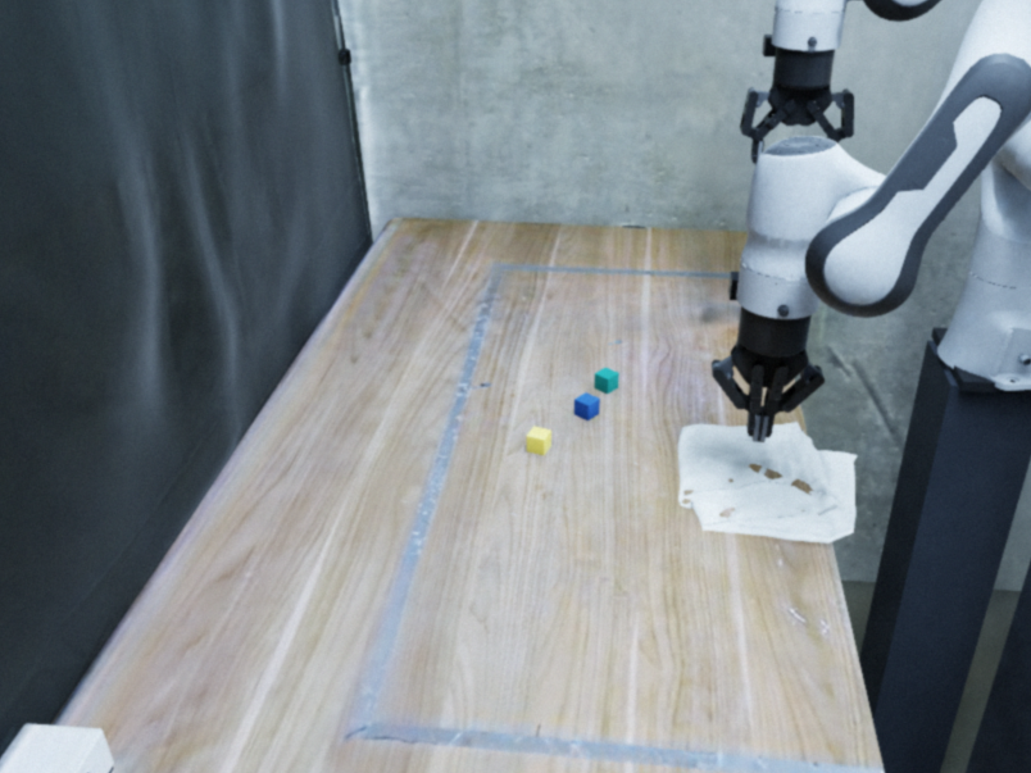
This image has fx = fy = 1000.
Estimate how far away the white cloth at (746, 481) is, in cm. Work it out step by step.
Real size: about 21.5 cm
Edges: (679, 480), (855, 483)
Size in pixels = sqrt((855 - 679)^2 + (483 - 480)^2) = 176 px
Depth = focal length * real size / size in pixels = 1000 * 21.5 / 176 = 122.2 cm
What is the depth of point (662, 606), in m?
1.03
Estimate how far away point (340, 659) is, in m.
0.96
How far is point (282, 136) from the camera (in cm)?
142.8
